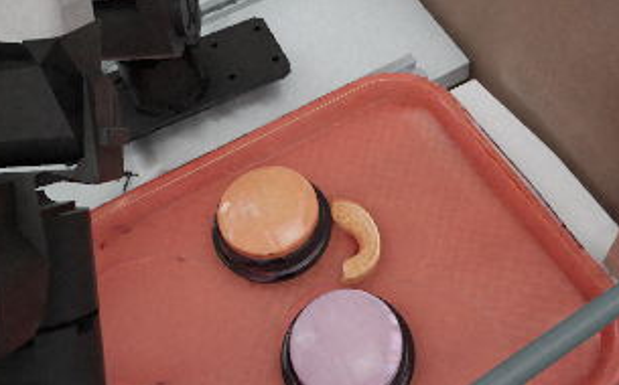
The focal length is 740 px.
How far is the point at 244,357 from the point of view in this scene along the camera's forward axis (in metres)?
0.511

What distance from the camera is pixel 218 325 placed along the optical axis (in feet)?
1.717

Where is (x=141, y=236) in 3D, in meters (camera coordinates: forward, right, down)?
(0.563, -0.123, 0.031)

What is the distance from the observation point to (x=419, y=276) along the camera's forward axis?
0.527m

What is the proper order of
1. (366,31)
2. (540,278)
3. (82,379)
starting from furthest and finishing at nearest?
(366,31) > (540,278) > (82,379)

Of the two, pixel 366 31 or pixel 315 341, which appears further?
pixel 366 31

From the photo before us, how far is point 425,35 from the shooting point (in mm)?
680

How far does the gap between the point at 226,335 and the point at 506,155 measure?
0.795ft

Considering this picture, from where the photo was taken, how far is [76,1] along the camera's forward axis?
0.332 meters

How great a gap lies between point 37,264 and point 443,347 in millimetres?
289

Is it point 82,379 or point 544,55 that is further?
point 544,55

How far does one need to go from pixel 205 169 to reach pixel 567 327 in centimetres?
38.0

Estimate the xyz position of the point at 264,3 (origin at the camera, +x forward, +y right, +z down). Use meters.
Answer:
(0.718, -0.044, -0.188)

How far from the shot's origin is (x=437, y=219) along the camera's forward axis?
0.547 metres

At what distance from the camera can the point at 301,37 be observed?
2.268 feet

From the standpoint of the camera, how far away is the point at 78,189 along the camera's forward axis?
2.061 ft

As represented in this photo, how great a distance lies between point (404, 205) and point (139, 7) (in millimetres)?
238
